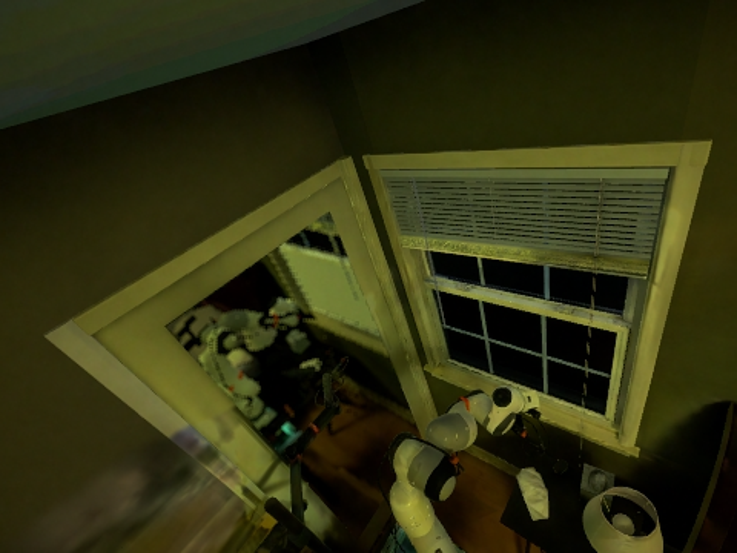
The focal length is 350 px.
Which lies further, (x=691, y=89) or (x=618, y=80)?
(x=618, y=80)

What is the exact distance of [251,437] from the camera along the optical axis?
1.32 metres

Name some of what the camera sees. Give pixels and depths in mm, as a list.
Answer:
- window sash [489,327]: 1540 mm
- table lamp [607,539]: 1030 mm
- white tissue [532,478]: 1510 mm

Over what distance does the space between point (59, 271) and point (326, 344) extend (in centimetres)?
88.5

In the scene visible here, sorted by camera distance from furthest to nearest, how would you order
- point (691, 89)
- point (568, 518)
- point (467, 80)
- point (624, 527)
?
point (568, 518), point (624, 527), point (467, 80), point (691, 89)

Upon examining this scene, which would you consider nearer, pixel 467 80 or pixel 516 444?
pixel 467 80

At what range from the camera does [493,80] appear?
875 millimetres

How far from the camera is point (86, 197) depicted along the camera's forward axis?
2.866 feet

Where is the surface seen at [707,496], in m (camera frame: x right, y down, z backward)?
(1.059, 0.688, -0.990)

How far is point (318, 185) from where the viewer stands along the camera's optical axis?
1.30 metres

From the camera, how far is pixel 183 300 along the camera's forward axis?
41.85 inches

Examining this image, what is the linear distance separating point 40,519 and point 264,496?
0.68 meters

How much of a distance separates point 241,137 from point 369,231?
614 millimetres

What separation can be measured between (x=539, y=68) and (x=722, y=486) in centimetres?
127.0

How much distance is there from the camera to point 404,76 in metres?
1.03

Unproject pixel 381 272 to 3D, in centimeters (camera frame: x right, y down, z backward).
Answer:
(7.0, -1.9, -163.8)

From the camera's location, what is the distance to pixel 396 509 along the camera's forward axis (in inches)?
37.47

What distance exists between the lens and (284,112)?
1187mm
